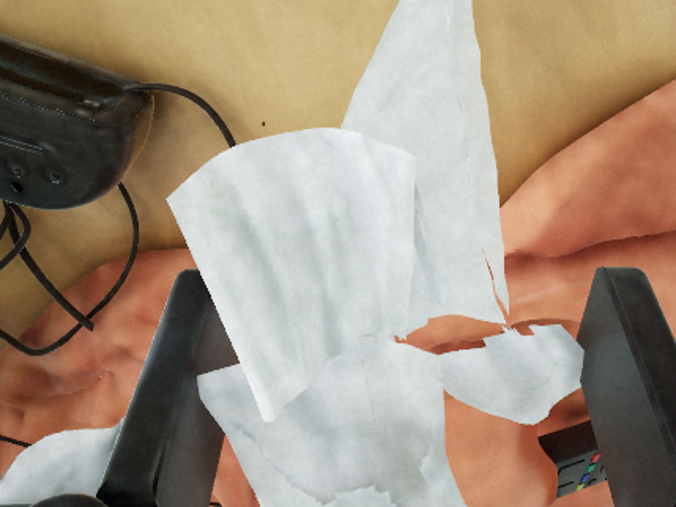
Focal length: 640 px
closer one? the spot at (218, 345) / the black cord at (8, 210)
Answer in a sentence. It looks like the spot at (218, 345) is nearer.
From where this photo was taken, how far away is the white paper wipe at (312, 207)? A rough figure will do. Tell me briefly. About 8 cm.
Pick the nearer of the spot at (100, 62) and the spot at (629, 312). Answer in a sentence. The spot at (629, 312) is in front.
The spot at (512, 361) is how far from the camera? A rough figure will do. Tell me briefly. Looks like 10 cm.
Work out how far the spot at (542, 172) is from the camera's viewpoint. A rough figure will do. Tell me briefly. About 31 cm from the camera.
